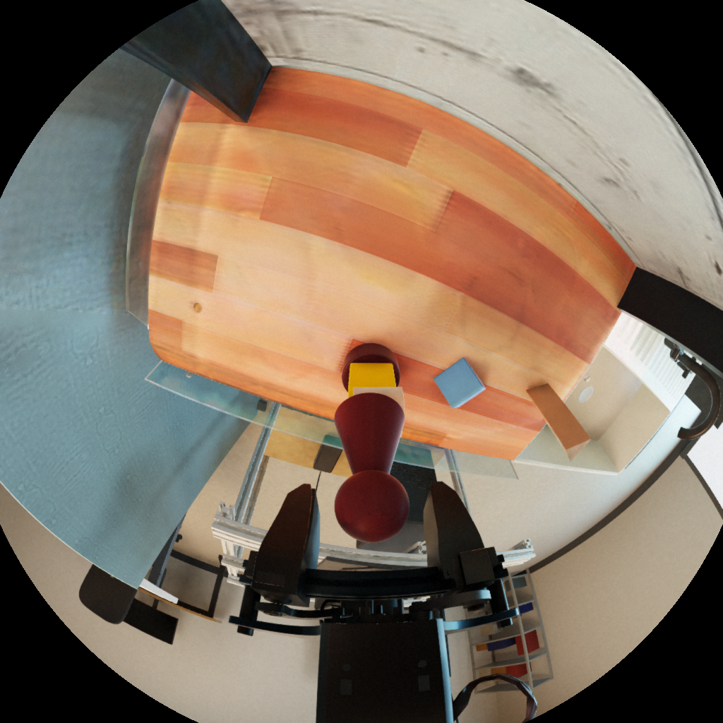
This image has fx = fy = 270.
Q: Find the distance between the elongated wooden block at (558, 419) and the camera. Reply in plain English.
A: Measured from the camera, the elongated wooden block at (558, 419) is 17 centimeters away.
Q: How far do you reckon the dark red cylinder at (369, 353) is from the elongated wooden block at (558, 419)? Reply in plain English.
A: In the real scene, the dark red cylinder at (369, 353) and the elongated wooden block at (558, 419) are separated by 16 centimeters, point to point.
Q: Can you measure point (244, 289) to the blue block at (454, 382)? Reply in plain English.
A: The direct distance between point (244, 289) and the blue block at (454, 382) works out to 17 centimeters.
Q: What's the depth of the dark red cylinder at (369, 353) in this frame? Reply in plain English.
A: The dark red cylinder at (369, 353) is at a depth of 18 centimeters.
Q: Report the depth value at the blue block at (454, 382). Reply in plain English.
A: The depth of the blue block at (454, 382) is 20 centimeters.
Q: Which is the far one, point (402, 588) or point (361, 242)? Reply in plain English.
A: Between point (402, 588) and point (361, 242), the greater distance from the camera belongs to point (361, 242).
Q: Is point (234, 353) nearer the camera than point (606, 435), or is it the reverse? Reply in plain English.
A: For point (234, 353) versus point (606, 435), closer to the camera is point (234, 353).
